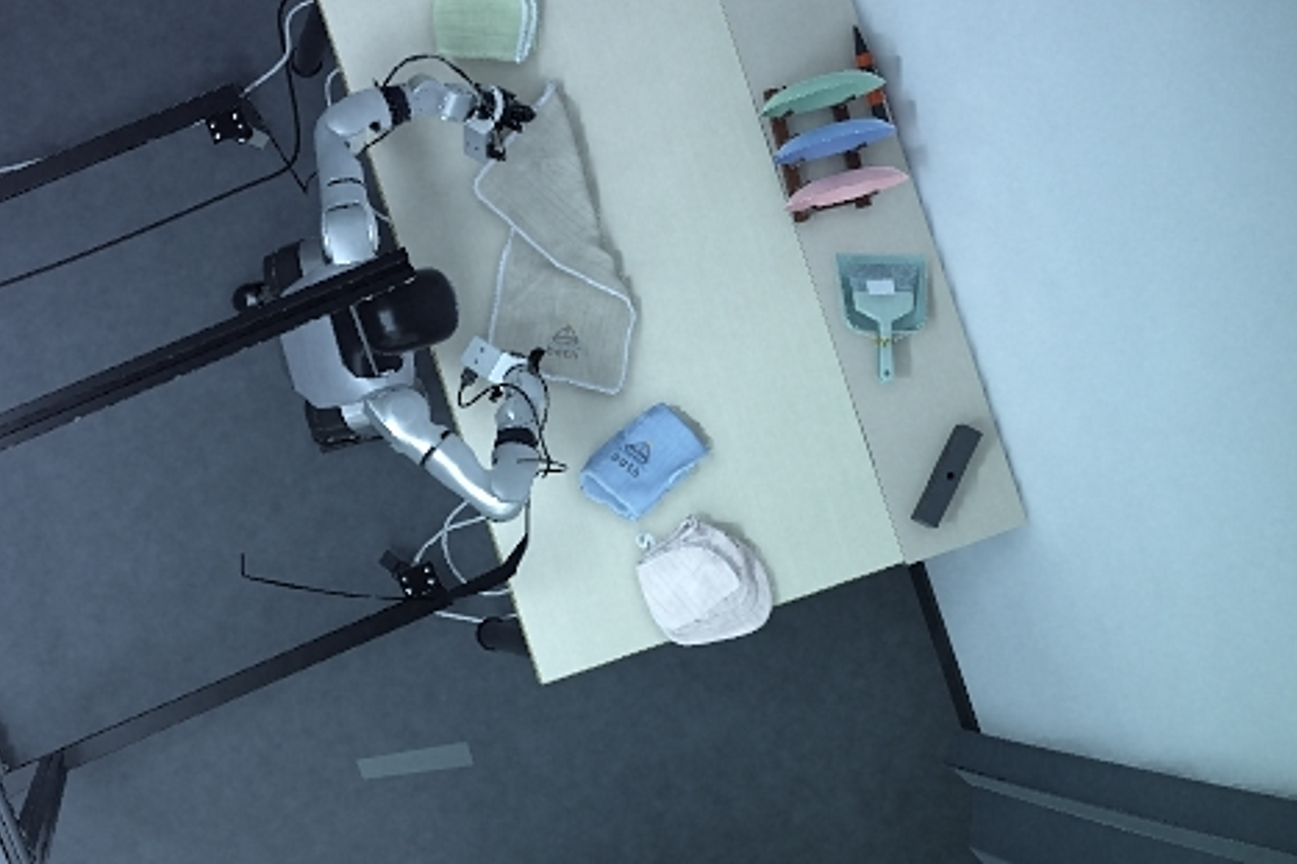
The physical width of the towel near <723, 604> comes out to 0.2 m.
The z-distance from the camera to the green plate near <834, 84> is 4.3 m.
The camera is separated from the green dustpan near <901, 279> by 4.5 m.
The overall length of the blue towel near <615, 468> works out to 0.2 m.
